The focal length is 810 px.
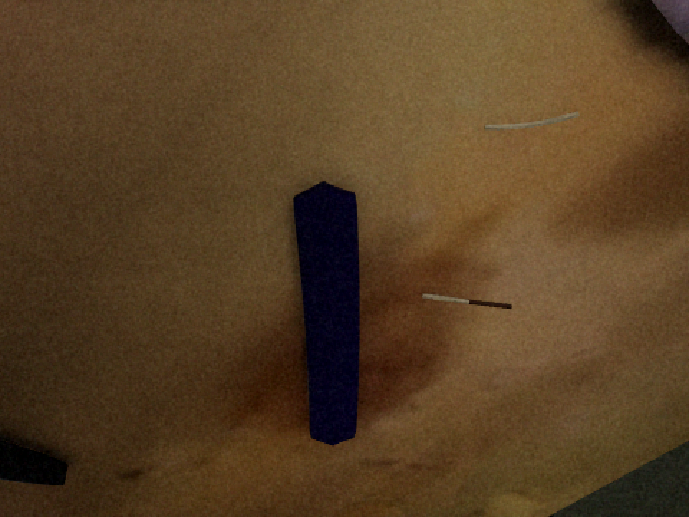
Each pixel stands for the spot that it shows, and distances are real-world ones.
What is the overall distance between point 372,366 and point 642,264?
0.195ft

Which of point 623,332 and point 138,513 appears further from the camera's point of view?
point 138,513

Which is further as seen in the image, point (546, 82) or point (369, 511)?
point (369, 511)

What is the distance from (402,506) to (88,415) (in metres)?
0.088

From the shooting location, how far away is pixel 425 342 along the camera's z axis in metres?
0.168

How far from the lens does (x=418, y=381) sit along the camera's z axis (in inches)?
7.01

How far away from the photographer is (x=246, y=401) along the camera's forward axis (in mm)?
181

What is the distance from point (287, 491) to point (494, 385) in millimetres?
66

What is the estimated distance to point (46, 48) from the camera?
4.61 inches

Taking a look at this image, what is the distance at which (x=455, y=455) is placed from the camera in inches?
7.92

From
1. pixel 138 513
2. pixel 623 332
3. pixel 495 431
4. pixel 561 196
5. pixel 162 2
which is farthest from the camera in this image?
pixel 138 513

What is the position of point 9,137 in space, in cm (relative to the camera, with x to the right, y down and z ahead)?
(-5.3, -1.9, 12.8)

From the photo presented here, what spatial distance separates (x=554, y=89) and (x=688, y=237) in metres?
0.045

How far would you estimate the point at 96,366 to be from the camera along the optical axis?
0.559 feet

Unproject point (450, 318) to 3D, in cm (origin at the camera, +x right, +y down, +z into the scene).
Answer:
(2.1, 1.2, 16.3)

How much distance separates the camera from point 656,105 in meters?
0.127

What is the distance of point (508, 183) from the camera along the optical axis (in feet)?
0.453
